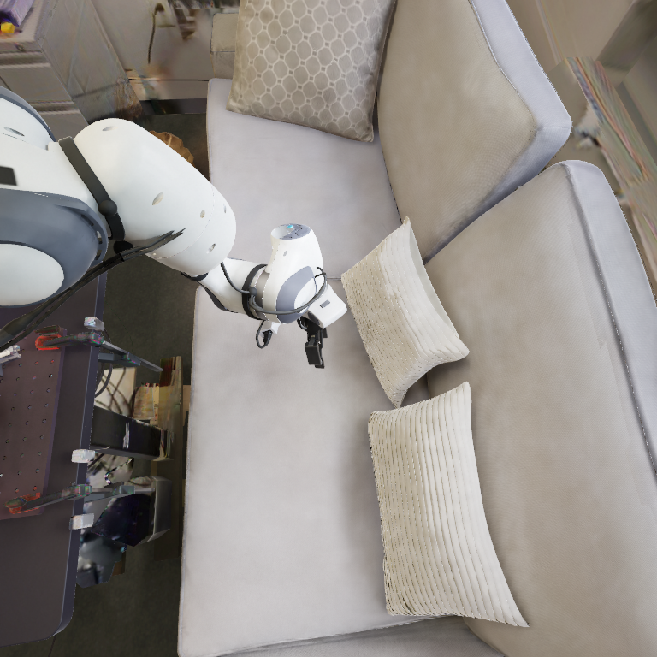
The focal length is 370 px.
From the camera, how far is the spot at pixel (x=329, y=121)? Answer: 127.1cm
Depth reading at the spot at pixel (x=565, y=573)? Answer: 60.7cm
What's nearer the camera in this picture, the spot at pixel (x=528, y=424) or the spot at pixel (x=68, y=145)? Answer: The spot at pixel (x=68, y=145)
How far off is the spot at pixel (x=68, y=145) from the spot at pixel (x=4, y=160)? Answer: 5.5cm
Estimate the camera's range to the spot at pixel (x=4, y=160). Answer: 27.8cm
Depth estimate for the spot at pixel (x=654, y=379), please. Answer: 58.4cm
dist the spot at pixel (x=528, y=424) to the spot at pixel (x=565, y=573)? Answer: 23.7cm
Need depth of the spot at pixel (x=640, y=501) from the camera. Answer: 55.0cm
